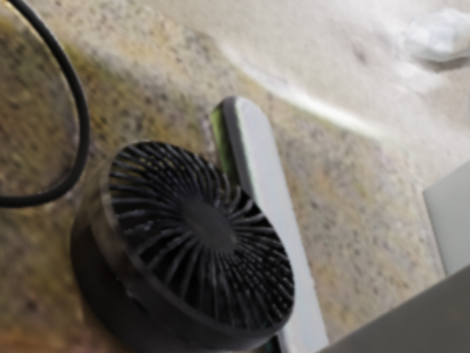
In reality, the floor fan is 193 mm wide.
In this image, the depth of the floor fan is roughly 858 mm.
